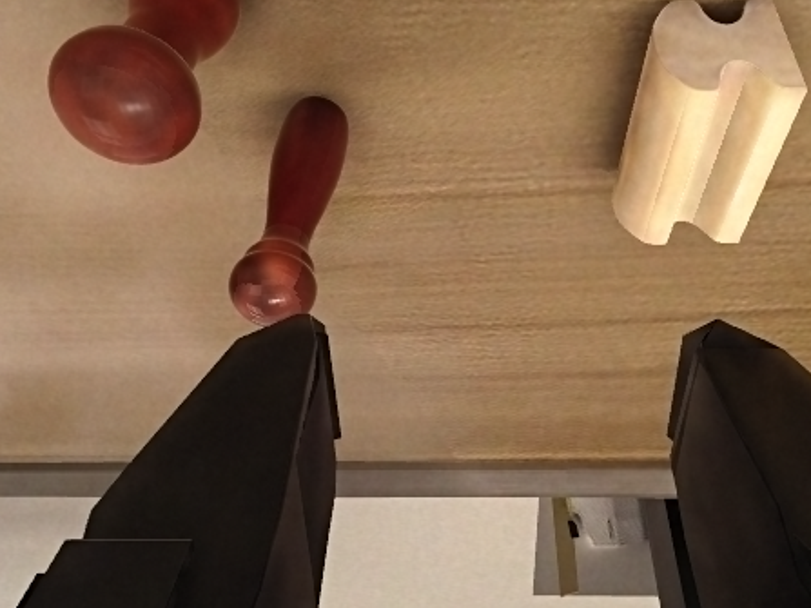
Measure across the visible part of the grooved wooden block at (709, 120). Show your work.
Physical span ≈ 3.5 cm
Opposite edges: (635, 102), (785, 139)
Span in the image = sqrt((785 - 635)^2 + (139 - 102)^2) = 154 px
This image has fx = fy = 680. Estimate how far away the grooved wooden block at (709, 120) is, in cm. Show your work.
Distance from the camera = focal length * physical span / span in the image = 680 * 3.5 / 154 = 15.5 cm
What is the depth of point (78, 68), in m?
0.123
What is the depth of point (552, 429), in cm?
31.2
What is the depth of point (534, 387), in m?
0.288
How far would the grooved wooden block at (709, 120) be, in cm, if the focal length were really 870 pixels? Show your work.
Distance from the camera = focal length * physical span / span in the image = 870 * 3.5 / 154 = 19.8 cm
